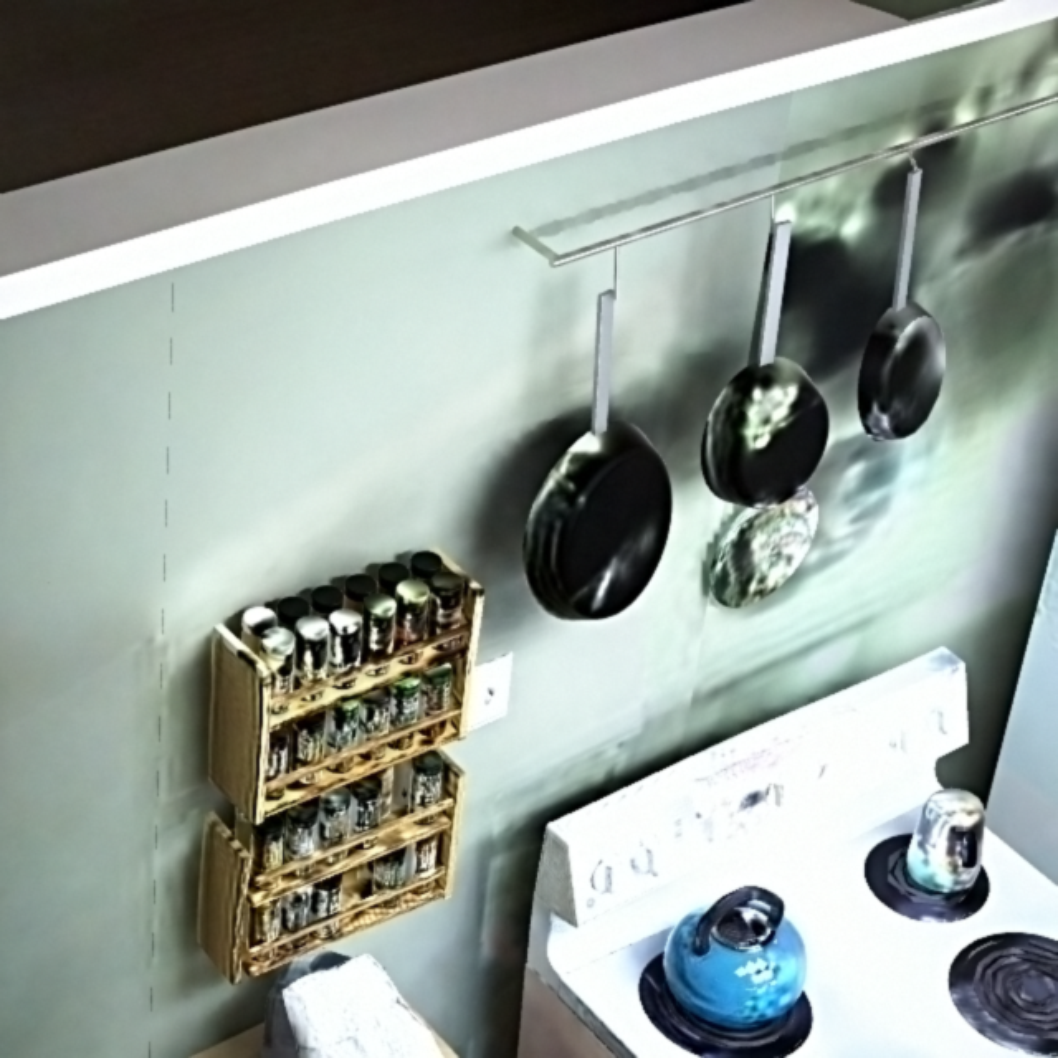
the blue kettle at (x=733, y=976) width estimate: 0.7 ft
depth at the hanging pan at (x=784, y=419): 10.9 ft
